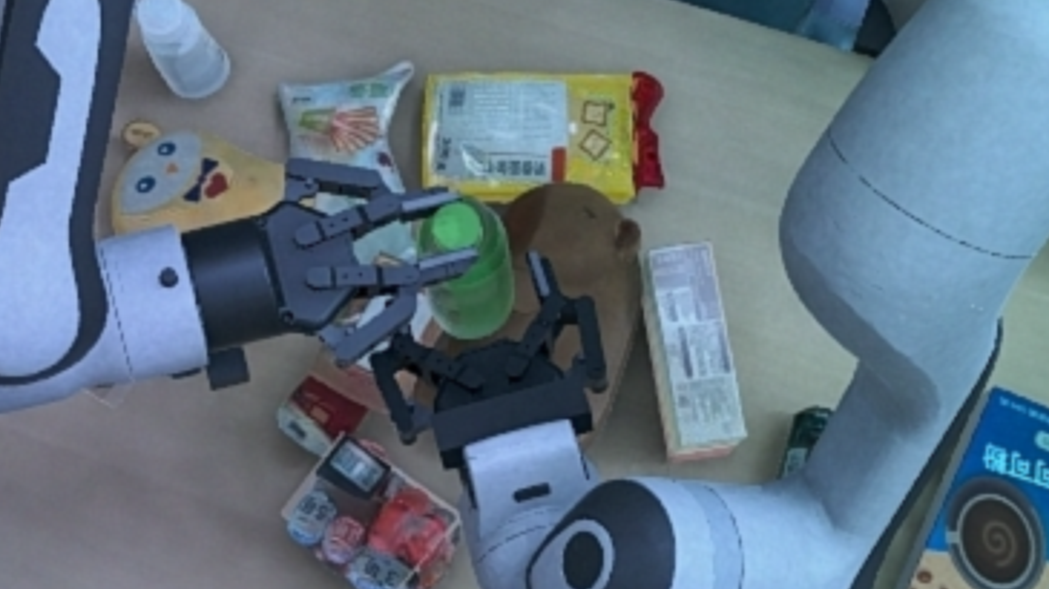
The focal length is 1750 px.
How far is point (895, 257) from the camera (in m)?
0.777
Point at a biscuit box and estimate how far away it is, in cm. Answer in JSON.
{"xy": [699, 369], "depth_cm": 128.9}
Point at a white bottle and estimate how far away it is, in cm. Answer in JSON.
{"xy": [208, 61], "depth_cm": 142.9}
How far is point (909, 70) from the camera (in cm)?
76.4
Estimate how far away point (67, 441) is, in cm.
143.8
